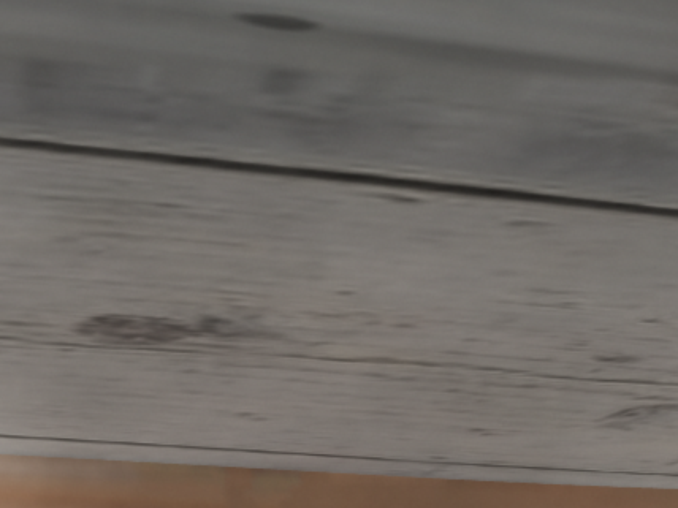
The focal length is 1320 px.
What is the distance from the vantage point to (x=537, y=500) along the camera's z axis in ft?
0.763

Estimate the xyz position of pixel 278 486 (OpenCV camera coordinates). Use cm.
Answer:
(-1.0, 3.9, 21.9)

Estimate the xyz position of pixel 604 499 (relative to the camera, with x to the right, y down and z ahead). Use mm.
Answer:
(47, 43, 237)

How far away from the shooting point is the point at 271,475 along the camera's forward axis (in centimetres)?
21.9

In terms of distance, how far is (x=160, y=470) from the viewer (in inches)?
8.42

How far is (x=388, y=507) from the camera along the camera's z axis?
0.734 feet

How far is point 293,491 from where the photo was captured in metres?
0.220

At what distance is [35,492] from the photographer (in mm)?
206

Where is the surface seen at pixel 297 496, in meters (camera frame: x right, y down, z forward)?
(-0.007, 0.040, 0.220)

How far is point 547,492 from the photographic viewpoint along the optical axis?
0.234m

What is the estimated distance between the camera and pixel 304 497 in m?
0.220

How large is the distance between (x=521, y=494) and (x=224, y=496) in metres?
0.053

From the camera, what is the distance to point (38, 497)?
20.6 cm
